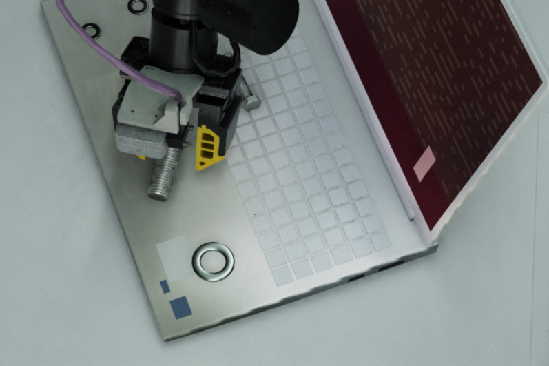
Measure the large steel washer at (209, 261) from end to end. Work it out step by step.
Actual size ≈ 3.7 cm
Edges: (191, 261), (234, 261)
Size in the image = 234 - 191 = 43 px
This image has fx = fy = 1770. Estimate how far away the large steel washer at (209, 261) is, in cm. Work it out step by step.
Depth = focal length · actual size / size in the image = 1770 · 3.7 / 43 = 152.3 cm
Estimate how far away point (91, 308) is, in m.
1.508
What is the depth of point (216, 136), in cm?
149.3
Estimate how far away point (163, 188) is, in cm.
153.2
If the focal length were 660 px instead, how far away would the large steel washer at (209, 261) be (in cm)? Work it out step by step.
Depth = focal length · actual size / size in the image = 660 · 3.7 / 43 = 56.8 cm
